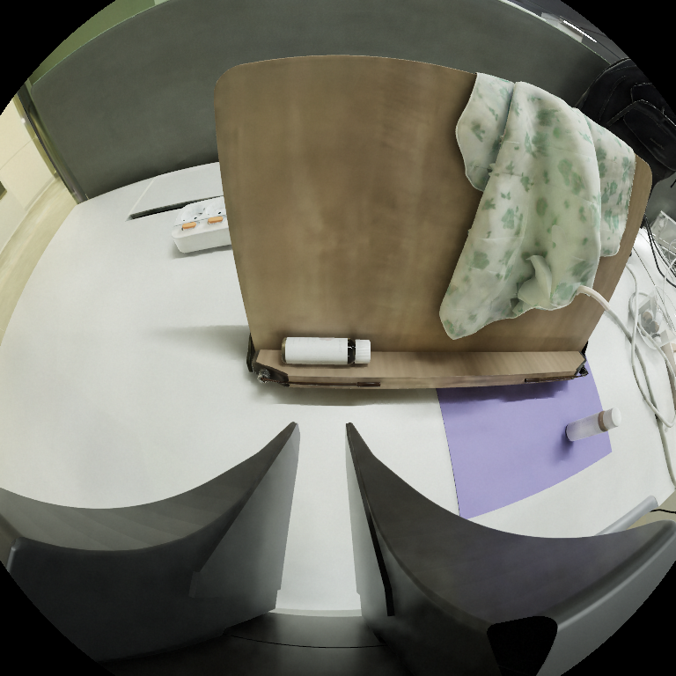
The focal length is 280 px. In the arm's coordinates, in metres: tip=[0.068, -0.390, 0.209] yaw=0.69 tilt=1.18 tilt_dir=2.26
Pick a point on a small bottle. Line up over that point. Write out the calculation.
Small bottle: at (354, 351)
Spot straight below the gripper: (328, 449)
Error right in the picture ≈ 0.022 m
Error up in the picture ≈ 0.079 m
Picture right, in the arm's axes = (cos(yaw), sin(yaw)) = (cos(0.69), sin(0.69)) = (0.771, 0.637)
Picture up, in the arm's axes = (-sin(yaw), cos(yaw)) = (-0.637, 0.771)
Move = error right × picture right + error up × picture up = 0.022 × (0.771, 0.637) + 0.079 × (-0.637, 0.771) = (-0.033, 0.075) m
Target = tip + move = (0.068, -0.390) + (-0.033, 0.075) = (0.035, -0.315) m
Distance to move = √((-0.033)² + 0.075²) = 0.082 m
Lined up to begin with (within 0.02 m)? 0.082 ≥ 0.02, so no
